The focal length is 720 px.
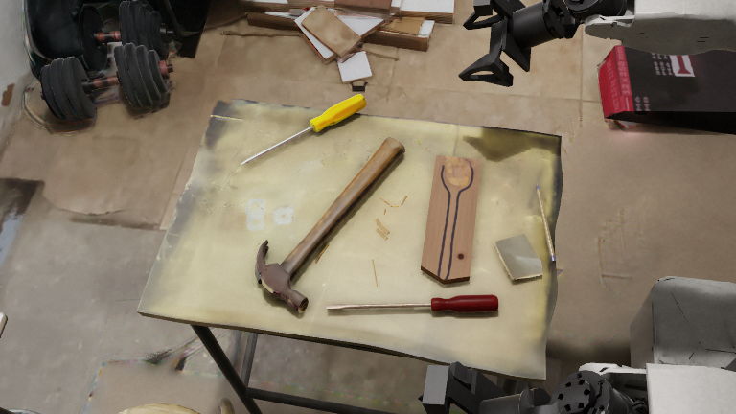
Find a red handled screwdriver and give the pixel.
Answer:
(470,301)

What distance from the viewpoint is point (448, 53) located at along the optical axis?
2223mm

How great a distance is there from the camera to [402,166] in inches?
45.99

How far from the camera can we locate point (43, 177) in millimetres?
2094

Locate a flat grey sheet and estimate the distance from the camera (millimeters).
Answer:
(520, 258), 1056 millimeters

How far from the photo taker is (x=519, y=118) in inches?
81.54

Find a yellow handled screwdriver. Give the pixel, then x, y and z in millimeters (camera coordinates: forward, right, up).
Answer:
(352, 107), at (1211, -27, 167)

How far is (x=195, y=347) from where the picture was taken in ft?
5.908

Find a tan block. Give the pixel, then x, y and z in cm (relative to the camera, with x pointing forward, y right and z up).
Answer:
(340, 44), at (220.2, -8.4, 49.8)

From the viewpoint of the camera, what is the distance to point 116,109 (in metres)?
2.209

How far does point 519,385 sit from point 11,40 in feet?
5.767

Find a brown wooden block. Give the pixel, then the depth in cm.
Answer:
[439,260], 105.7 cm

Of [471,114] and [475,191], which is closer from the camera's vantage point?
[475,191]

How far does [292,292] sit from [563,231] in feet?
3.405

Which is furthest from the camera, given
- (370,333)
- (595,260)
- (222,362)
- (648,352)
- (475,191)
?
(595,260)

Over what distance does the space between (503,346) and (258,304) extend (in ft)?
1.178

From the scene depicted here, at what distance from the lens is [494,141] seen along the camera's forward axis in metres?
1.180

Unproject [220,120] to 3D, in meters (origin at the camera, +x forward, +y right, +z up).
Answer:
(1.247, -0.255, 0.151)

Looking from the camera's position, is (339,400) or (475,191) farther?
(339,400)

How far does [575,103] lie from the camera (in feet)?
6.835

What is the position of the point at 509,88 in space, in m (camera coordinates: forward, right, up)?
(2.131, 0.420, 0.351)

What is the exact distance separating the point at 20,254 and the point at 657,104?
1.790 m
